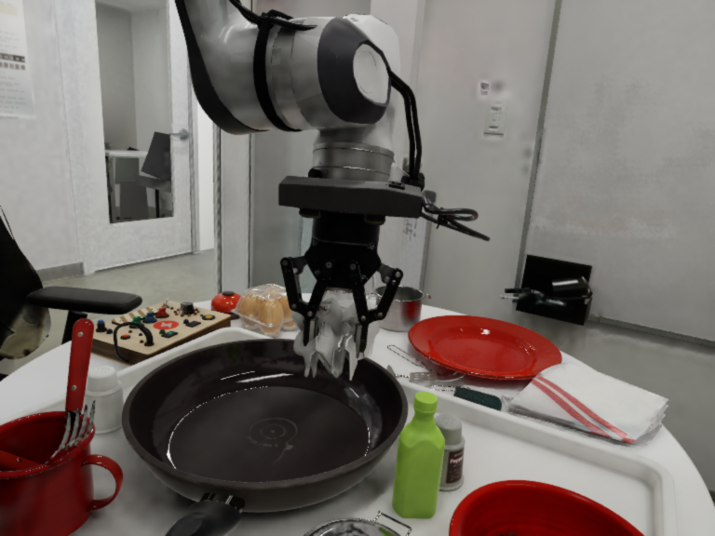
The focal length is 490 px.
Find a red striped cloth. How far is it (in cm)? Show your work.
Location: (604, 408)
Opposite edges: (527, 385), (661, 420)
Apparent span = sqrt((661 - 527)^2 + (420 - 385)^2) = 138 px
Real span ≈ 17.5 cm
Distance from the camera = focal length * real span / apparent span = 490 * 17.5 / 138 = 62.1 cm
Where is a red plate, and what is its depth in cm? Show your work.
Location: (466, 355)
Opposite edges: (407, 334), (562, 360)
Apparent span = sqrt((562 - 407)^2 + (360 - 334)^2) = 157 px
Real span ≈ 25.5 cm
Distance from the camera = focal length * real span / apparent span = 490 * 25.5 / 157 = 79.6 cm
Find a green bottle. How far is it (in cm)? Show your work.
Location: (420, 503)
Opposite edges: (395, 467), (441, 472)
Apparent span = sqrt((441 - 395)^2 + (472 - 467)^2) = 46 px
Real span ≈ 4.2 cm
Distance from the camera = focal length * real span / apparent span = 490 * 4.2 / 46 = 44.7 cm
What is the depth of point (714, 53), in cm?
131.6
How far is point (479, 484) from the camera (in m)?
0.52
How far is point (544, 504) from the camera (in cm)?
44.2
